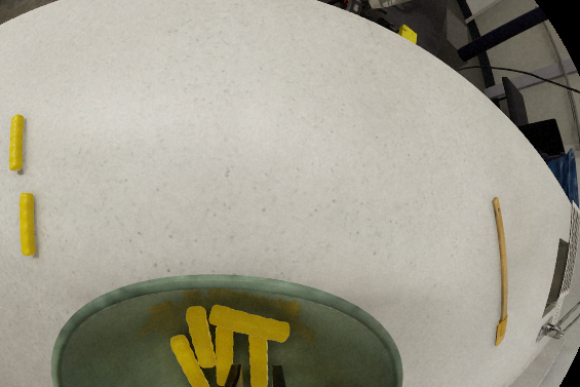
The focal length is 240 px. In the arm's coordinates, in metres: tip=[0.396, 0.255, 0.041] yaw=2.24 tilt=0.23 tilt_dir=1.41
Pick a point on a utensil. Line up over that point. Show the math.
Utensil: pixel (503, 262)
Spot straight below the gripper: (254, 363)
Offset right in the picture ≈ 0.340 m
Offset up in the picture ≈ 0.030 m
Picture right, in the arm's axes = (cos(yaw), sin(yaw)) = (cos(2.24), sin(2.24)) = (-0.620, 0.784)
Picture up, in the arm's axes = (-sin(yaw), cos(yaw)) = (-0.784, -0.620)
Move = offset right × picture right + offset up × picture up = 0.340 × (-0.620, 0.784) + 0.030 × (-0.784, -0.620) = (-0.234, 0.248) m
Goal = tip + move = (0.396, 0.255) + (-0.234, 0.248) = (0.162, 0.503) m
Length of the move = √((-0.234)² + 0.248²) = 0.341 m
Lined up before moving (within 0.02 m)? 0.341 ≥ 0.02, so no
